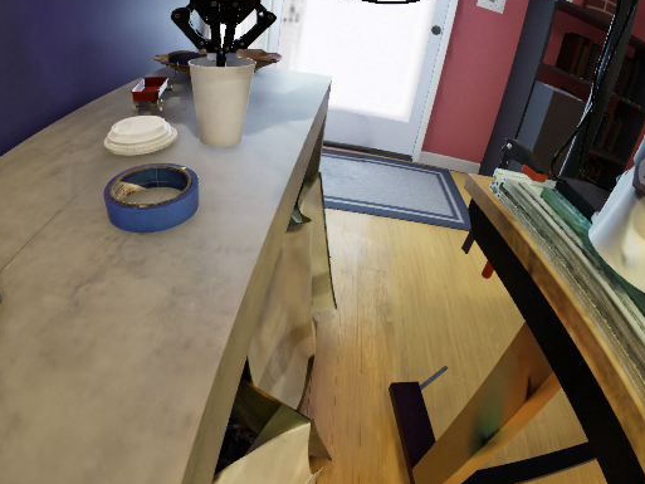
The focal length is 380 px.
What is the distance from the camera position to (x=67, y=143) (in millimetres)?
461

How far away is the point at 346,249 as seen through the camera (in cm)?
160.9

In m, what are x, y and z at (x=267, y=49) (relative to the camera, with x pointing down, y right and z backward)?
(-1.177, -0.337, -2.132)

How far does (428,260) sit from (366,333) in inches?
21.19

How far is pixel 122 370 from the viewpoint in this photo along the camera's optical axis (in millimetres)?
207

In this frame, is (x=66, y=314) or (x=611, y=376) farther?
(x=611, y=376)

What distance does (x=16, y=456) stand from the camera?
0.142 m

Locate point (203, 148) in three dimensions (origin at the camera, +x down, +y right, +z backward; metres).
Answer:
(-0.122, -0.155, -0.474)

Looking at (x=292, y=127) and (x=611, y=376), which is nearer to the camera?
(x=611, y=376)

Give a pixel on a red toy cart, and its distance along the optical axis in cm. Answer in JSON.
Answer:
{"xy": [157, 84], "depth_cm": 62.5}

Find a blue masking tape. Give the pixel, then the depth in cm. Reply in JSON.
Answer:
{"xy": [137, 223], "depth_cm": 31.1}

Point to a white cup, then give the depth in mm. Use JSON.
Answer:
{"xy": [211, 98], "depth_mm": 433}

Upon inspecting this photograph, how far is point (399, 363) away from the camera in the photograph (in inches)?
45.56

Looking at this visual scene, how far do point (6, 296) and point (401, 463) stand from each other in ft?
3.163

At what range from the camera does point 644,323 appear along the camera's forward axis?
0.288 metres

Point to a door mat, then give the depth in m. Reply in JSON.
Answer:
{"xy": [425, 194], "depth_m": 2.124}

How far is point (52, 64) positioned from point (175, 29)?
0.554 m

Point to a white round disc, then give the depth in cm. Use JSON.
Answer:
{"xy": [111, 148], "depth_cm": 43.4}

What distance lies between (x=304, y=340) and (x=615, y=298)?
2.763ft

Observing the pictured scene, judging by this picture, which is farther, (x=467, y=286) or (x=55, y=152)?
(x=467, y=286)

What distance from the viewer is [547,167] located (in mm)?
1845

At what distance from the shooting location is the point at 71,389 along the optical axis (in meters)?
0.187
